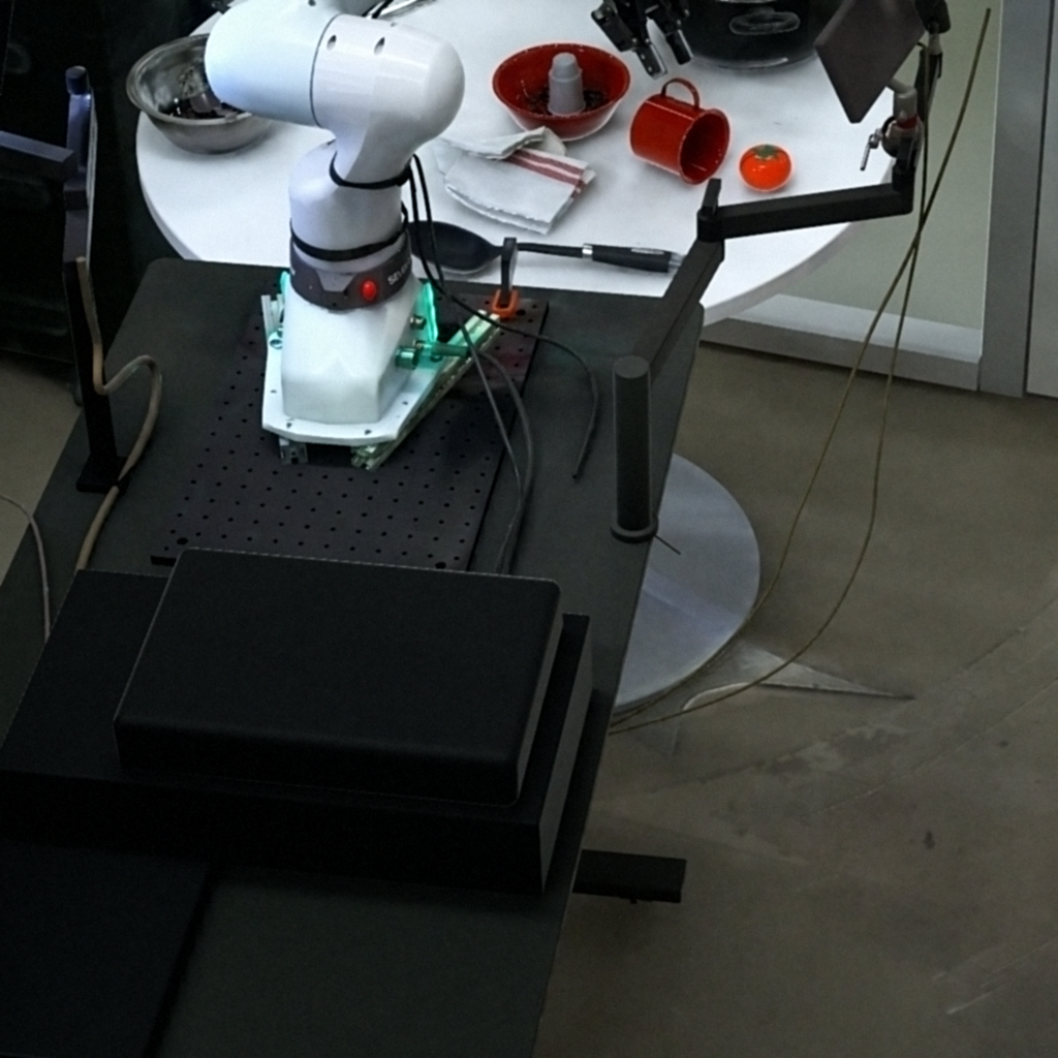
Q1. To pick up the red mug seen at 692,142, how wide is it across? Tell me briefly.
A1. The red mug seen at 692,142: about 0.12 metres.

Q2. If I drew a straight line from the white towel seen at 483,173 to the steel bowl seen at 160,99, how long would it be? Tell me briefly.
A2. About 0.43 metres apart.

Q3. i need the depth for the red bowl seen at 598,68
Tell me briefly.
A3. It's roughly 4.01 metres from the lens.

